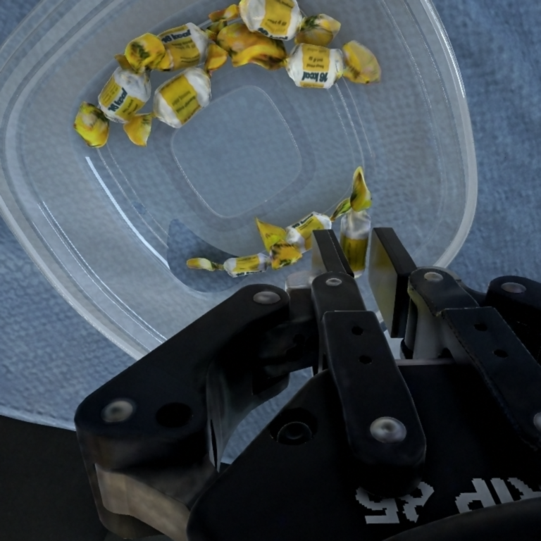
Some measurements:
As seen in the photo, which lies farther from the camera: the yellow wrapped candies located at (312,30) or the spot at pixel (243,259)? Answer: The spot at pixel (243,259)
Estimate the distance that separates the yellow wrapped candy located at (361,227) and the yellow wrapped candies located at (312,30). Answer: 10.2 centimetres
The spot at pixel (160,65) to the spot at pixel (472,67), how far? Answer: 15.0 centimetres
